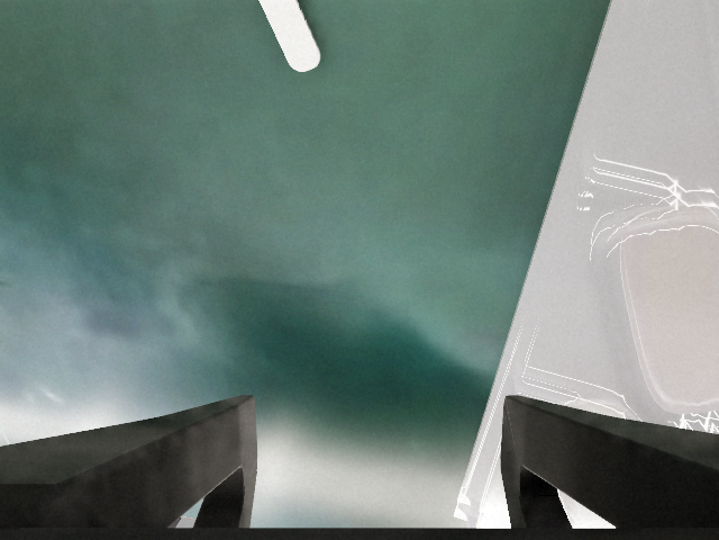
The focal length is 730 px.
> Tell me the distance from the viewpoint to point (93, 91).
22.9 centimetres.
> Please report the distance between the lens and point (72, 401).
32.0 centimetres.
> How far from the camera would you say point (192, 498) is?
8.5 centimetres.
